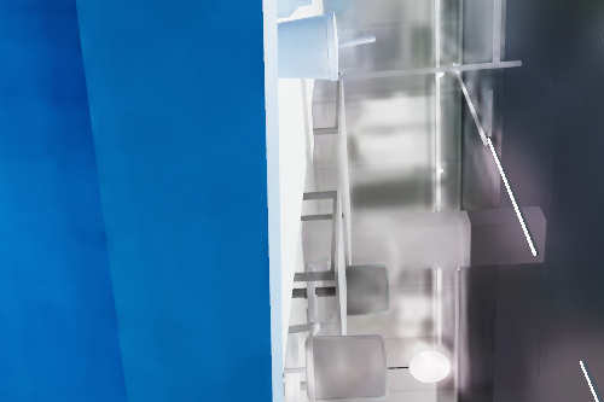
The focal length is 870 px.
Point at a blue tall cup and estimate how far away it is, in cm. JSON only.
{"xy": [302, 46], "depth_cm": 116.2}
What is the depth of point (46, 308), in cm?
20.0
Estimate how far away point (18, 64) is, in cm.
17.2
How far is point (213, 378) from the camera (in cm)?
3.5
